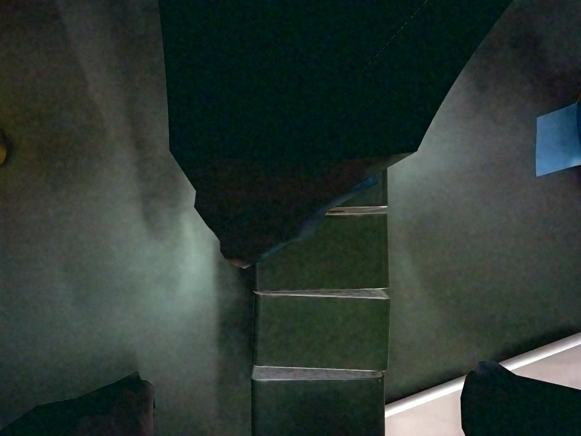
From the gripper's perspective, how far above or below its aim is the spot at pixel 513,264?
up: 1.9 centimeters
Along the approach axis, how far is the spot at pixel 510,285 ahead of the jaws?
5.3 centimeters
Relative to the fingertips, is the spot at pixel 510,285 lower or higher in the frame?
higher
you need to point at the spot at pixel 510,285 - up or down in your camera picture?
up
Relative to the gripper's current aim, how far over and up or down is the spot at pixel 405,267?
right: 3.9 centimeters, up: 1.8 centimeters
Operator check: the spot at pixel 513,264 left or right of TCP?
right
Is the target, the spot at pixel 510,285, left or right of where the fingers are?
right
